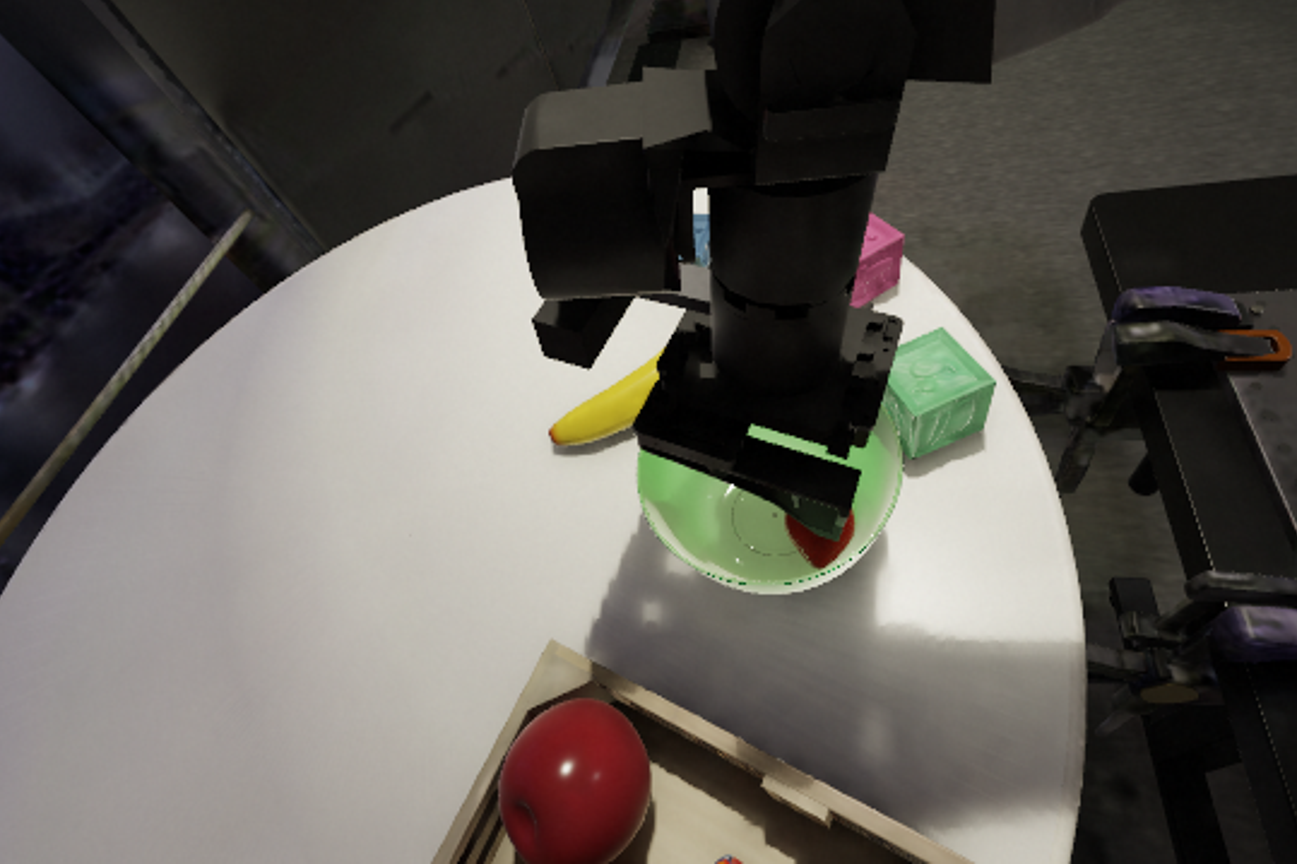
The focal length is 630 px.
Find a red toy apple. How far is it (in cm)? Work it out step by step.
Pixel: (549, 800)
Endpoints: (498, 780), (652, 780)
Apparent span = 652 − 498 = 154 px
True span ≈ 7.7 cm
Depth = focal length × true span ÷ apparent span = 630 × 7.7 ÷ 154 = 31.5 cm
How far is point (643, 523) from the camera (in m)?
0.46
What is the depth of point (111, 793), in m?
0.46
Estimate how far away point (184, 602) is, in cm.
54.5
